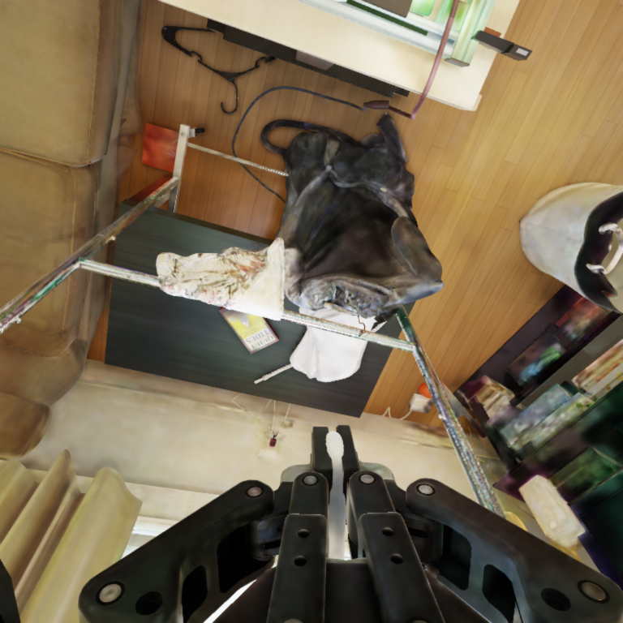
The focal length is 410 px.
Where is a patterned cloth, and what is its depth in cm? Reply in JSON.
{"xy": [202, 275], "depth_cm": 84.1}
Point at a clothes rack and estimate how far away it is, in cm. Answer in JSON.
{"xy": [51, 277], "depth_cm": 67.1}
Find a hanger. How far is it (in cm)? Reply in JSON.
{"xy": [166, 35], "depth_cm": 130.5}
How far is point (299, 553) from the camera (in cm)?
10.1
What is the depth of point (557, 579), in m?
0.098
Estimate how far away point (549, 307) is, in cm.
183.2
